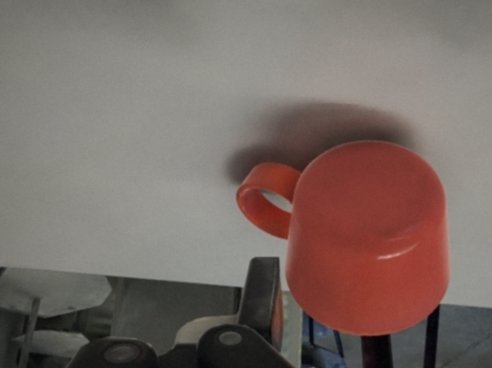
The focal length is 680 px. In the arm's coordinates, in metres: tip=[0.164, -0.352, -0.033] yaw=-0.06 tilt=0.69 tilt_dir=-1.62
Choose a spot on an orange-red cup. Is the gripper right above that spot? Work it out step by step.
Orange-red cup: pixel (337, 254)
Where the gripper would land: (401, 91)
Error right in the picture ≈ -0.019 m
Error up in the picture ≈ -0.020 m
Picture right, in the arm's axes = (cos(yaw), sin(yaw)) = (cos(-0.06), sin(-0.06)) = (0.998, -0.060)
Picture up, in the arm's axes = (-sin(yaw), cos(yaw)) = (0.060, 0.998)
Move = error right * picture right + error up * picture up = -0.019 * (0.998, -0.060) + (-0.020) * (0.060, 0.998) = (-0.020, -0.019) m
Target = tip + move = (0.164, -0.352) + (-0.020, -0.019) = (0.144, -0.371) m
Distance to move = sqrt((-0.020)^2 + (-0.019)^2) = 0.028 m
Lined up (within 0.02 m)? 0.028 >= 0.02, so no
